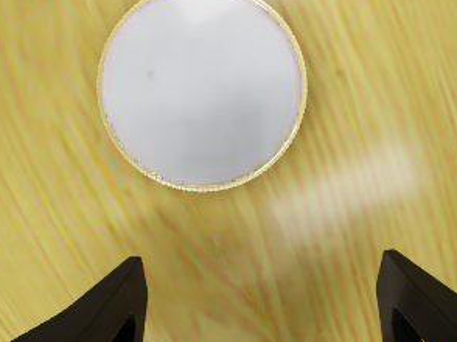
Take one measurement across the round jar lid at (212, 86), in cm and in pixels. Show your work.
Physical size ≈ 8.6 cm
Edge pixels: (96, 86), (305, 86)
Size in pixels = 305 - 96 = 209 px
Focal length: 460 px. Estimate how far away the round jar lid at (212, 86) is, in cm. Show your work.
Depth = focal length × physical size / size in pixels = 460 × 8.6 / 209 = 18.9 cm
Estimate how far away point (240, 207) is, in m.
0.20
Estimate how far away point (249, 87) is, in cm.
18.5
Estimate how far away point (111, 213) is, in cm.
20.4
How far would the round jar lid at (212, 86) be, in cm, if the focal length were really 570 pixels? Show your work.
Depth = focal length × physical size / size in pixels = 570 × 8.6 / 209 = 23.5 cm
